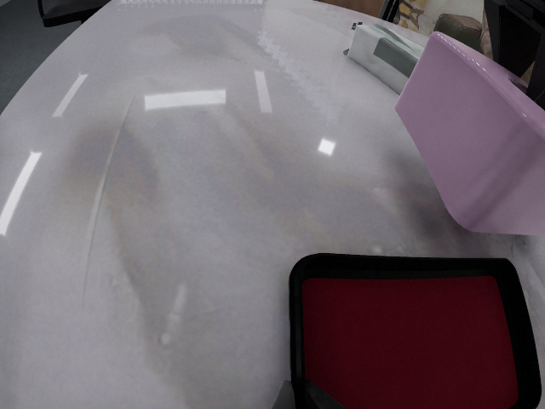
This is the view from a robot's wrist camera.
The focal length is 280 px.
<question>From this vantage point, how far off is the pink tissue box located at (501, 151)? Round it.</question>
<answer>About 9 centimeters.</answer>
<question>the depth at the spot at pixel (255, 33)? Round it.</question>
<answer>About 30 centimeters.</answer>
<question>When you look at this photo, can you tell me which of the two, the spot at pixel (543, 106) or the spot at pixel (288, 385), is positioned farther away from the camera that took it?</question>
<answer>The spot at pixel (543, 106).</answer>
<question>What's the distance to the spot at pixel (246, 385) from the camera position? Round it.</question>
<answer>About 10 centimeters.</answer>
